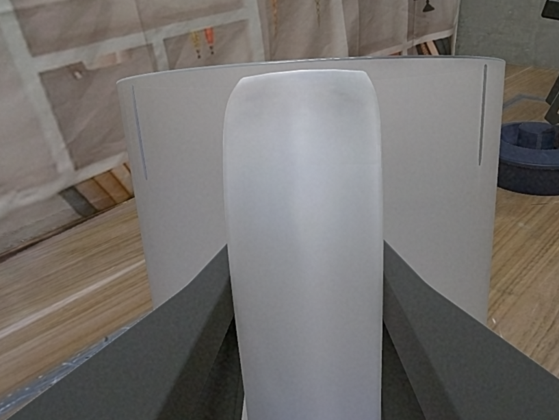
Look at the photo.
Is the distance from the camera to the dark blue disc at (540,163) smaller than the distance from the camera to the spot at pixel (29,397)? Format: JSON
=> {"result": false}
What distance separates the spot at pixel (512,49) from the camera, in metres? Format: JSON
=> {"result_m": 1.039}
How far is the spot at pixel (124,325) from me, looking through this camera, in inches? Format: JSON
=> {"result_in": 17.9}
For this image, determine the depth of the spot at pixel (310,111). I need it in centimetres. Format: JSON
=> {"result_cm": 8.7}
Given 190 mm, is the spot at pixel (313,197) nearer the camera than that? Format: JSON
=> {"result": true}
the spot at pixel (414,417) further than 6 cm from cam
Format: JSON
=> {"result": true}
